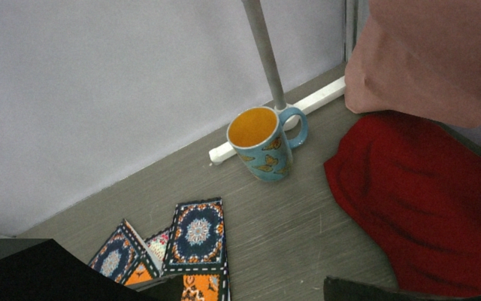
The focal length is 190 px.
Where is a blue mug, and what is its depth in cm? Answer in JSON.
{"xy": [244, 135], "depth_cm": 34.8}
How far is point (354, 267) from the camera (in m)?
0.24
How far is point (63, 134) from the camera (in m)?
0.45
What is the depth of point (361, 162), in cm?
28.7
